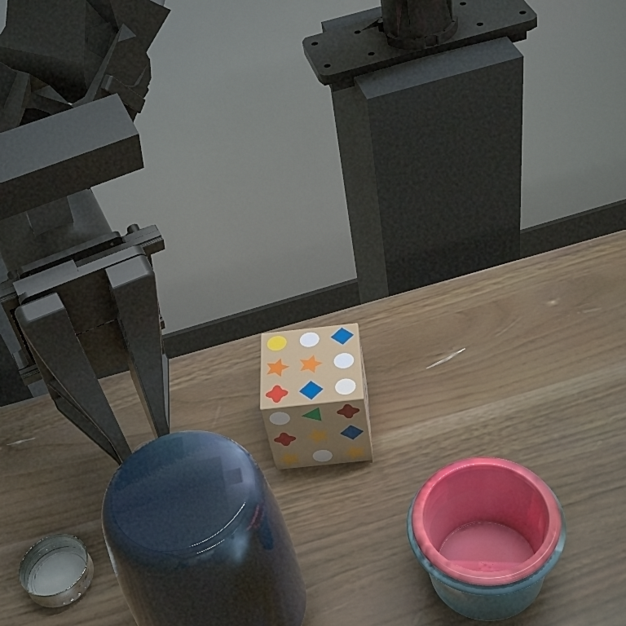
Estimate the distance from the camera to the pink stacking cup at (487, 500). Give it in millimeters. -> 518 millimeters.
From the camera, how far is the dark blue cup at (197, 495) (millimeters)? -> 427 millimeters.
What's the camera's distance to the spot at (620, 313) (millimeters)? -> 627 millimeters or so.
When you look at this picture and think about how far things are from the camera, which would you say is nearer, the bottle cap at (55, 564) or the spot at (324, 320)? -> It looks like the bottle cap at (55, 564) is nearer.
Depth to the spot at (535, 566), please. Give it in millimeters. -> The camera is 459 millimeters from the spot at (535, 566).
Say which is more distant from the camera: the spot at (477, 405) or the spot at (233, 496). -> My answer is the spot at (477, 405).
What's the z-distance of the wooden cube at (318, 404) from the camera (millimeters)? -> About 536 millimeters.
